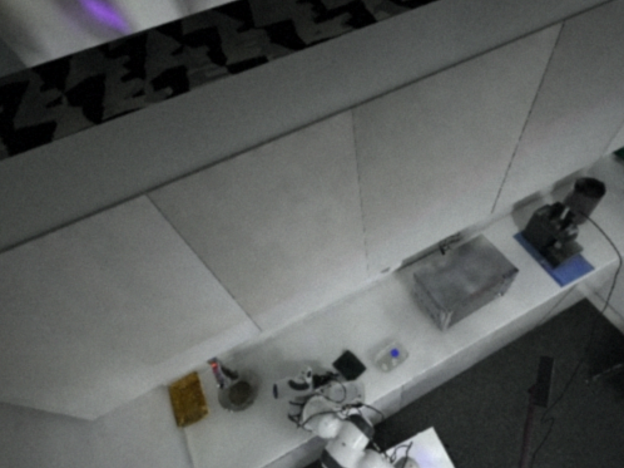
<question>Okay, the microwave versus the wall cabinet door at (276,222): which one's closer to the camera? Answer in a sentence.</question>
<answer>Between the microwave and the wall cabinet door at (276,222), the one more in the foreground is the wall cabinet door.</answer>
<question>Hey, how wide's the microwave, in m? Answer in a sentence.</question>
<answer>Side to side, the width of the microwave is about 0.50 metres.</answer>
